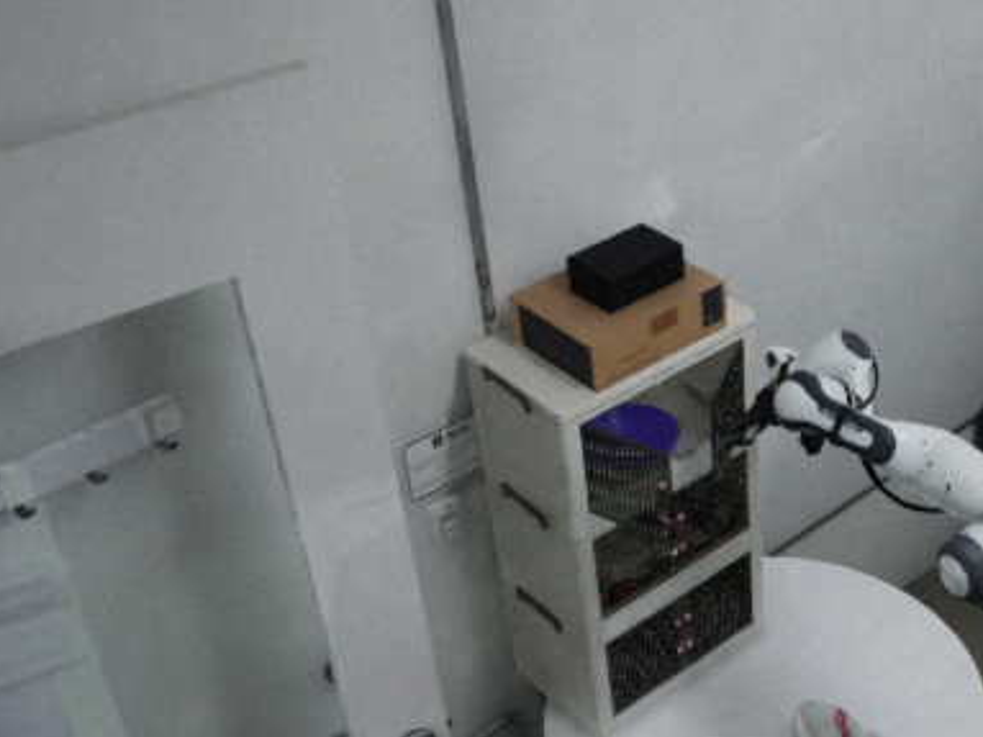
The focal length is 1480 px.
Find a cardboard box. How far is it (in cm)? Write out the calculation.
Location: (653, 324)
Edge pixels: (513, 332), (725, 323)
Apparent size = sqrt((725 - 513)**2 + (332 - 323)**2) = 212 px
True size ~ 39.0 cm
Depth = focal length * true size / apparent size = 1480 * 39.0 / 212 = 272.3 cm
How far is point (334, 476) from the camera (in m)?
2.308
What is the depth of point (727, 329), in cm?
274.3
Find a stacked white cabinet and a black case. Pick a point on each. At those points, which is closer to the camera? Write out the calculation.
Stacked white cabinet: pixel (683, 525), depth ~ 288.0 cm
Black case: pixel (599, 265), depth ~ 261.3 cm
Comparison: 261.3 < 288.0
Closer to the camera: black case
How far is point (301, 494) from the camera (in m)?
2.287
